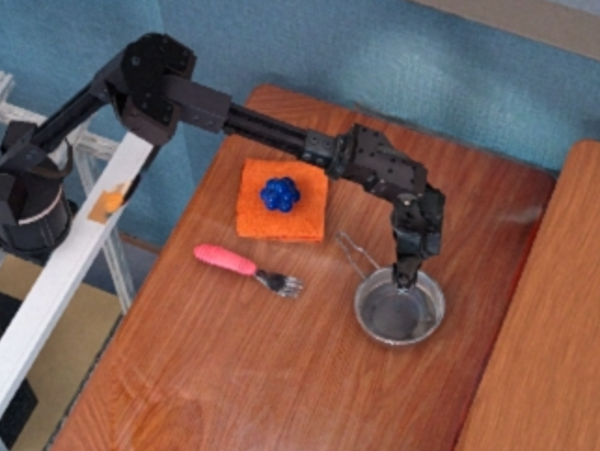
Prompt: Would you say the fork located at x=218, y=258 lies more than 3 m from where the camera is? Reply YES or NO.
Response: NO

Prompt: Range to the blue grapes located at x=272, y=194? Tell me briefly.
Response: Approximately 1.40 m.

Prompt: How far is the silver pan located at x=407, y=317 from me, looking through this camera? Answer in a sentence.
Response: It's roughly 1.35 m from the lens.

Prompt: What's the distance to the orange towel located at x=299, y=226 from the camera position? Tell me briefly.
Response: 1.41 m or so.

Prompt: Can you see whether point x=4, y=317 or point x=416, y=368 is farther from the camera? Answer in a sentence.
Response: Point x=4, y=317 is further away.

Prompt: Checking: how far is point x=334, y=239 from my camera right now? Tell me briefly.
Response: Depth: 1.41 m.

Prompt: the depth at point x=233, y=310? Tell me briefly.
Response: Around 1.36 m.

